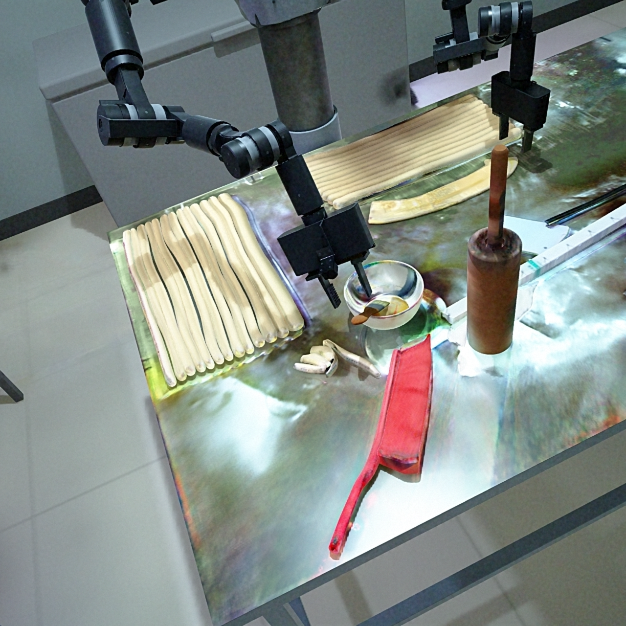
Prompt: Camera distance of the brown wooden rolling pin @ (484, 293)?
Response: Depth: 91.2 centimeters.

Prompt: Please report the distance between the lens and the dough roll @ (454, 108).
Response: I'd estimate 156.4 centimeters.

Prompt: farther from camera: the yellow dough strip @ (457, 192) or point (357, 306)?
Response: Looks like the yellow dough strip @ (457, 192).

